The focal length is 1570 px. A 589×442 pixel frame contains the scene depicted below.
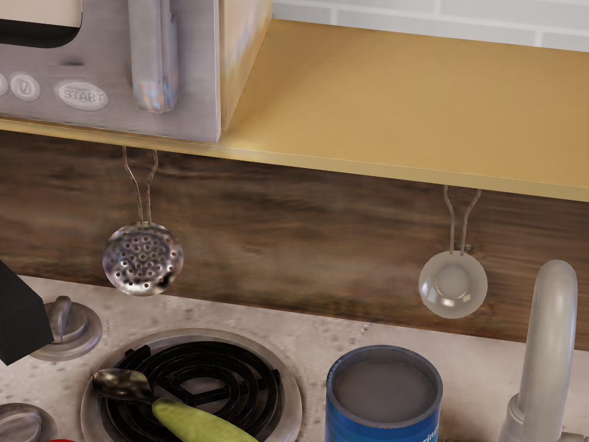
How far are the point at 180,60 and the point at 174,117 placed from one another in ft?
0.11

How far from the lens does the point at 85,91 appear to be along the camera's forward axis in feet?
2.50

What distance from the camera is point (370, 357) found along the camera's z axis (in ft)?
2.92

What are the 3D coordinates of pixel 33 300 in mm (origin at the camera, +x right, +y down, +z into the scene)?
(-118, 36, 709)

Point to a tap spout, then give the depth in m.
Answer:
(552,340), 0.743 m

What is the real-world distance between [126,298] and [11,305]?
33.1 cm

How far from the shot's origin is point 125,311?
1.03 meters

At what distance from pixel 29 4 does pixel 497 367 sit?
1.328 feet

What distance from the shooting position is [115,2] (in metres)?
0.73

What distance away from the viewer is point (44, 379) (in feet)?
3.20

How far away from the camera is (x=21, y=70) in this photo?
760mm

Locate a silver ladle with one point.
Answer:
[448, 278]

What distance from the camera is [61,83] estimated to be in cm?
76.1

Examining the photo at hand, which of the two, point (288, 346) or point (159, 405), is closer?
point (159, 405)

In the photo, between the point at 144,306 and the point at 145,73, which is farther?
the point at 144,306

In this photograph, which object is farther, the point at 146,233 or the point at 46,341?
the point at 146,233

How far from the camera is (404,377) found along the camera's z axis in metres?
0.88

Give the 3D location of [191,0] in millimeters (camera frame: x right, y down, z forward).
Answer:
(-47, -101, 718)

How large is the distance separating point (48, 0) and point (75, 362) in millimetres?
315

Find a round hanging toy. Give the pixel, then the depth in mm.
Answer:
[133,289], 972 mm
